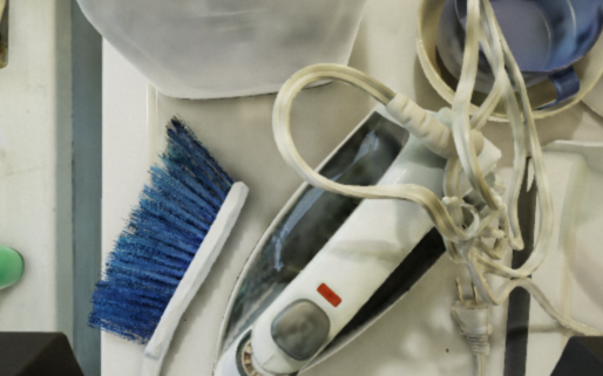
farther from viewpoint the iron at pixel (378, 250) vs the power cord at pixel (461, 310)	power cord
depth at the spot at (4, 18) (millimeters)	433
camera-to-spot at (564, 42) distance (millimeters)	299
